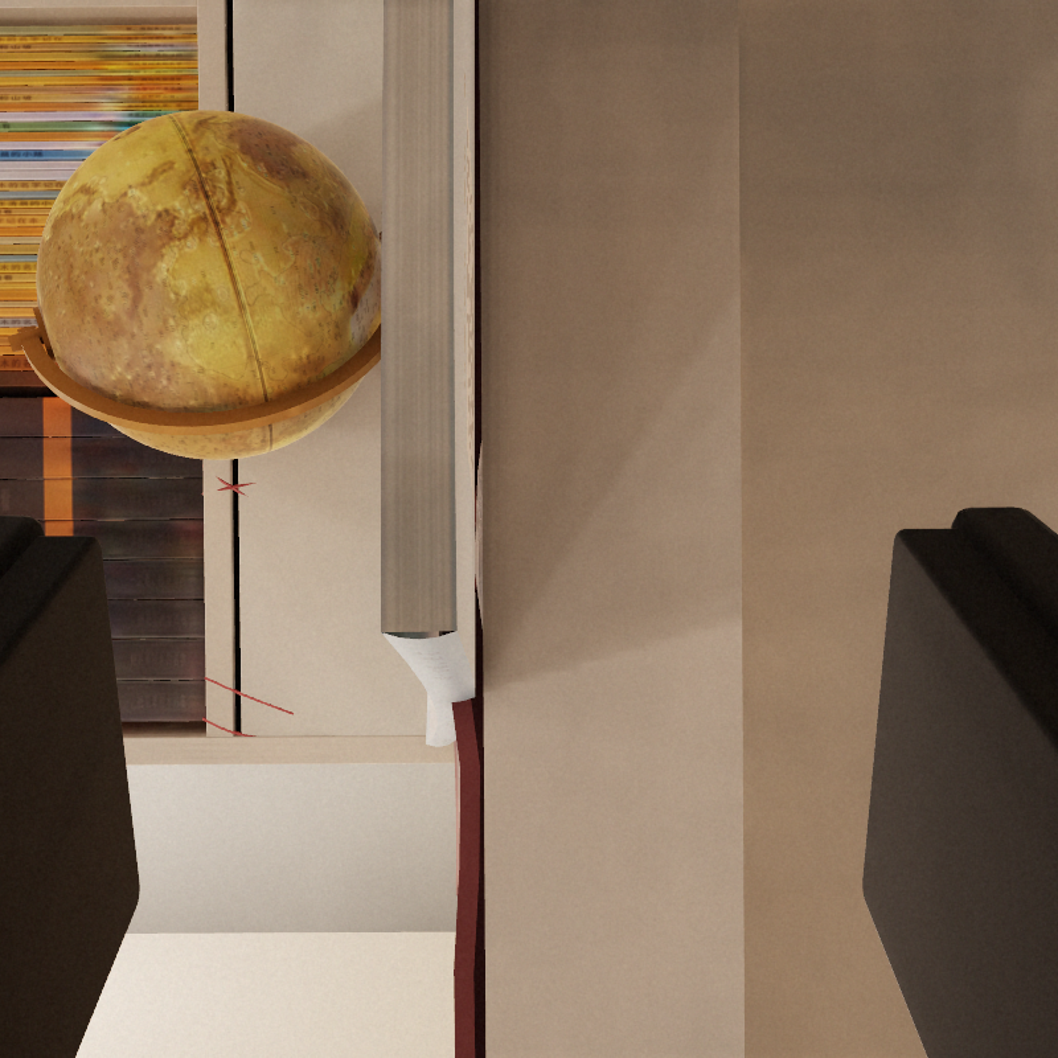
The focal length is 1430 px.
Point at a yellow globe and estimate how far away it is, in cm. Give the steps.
Pixel: (196, 290)
Edges: (53, 205), (373, 366)
Span in the image = √((373 - 53)² + (366 - 205)²) = 358 px
Physical span ≈ 19.9 cm
Distance from the camera = focal length × physical span / span in the image = 1430 × 19.9 / 358 = 79.5 cm
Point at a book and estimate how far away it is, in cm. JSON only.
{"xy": [443, 267], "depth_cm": 9.8}
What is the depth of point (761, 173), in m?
0.207
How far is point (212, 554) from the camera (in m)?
0.973
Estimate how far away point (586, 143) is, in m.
0.154
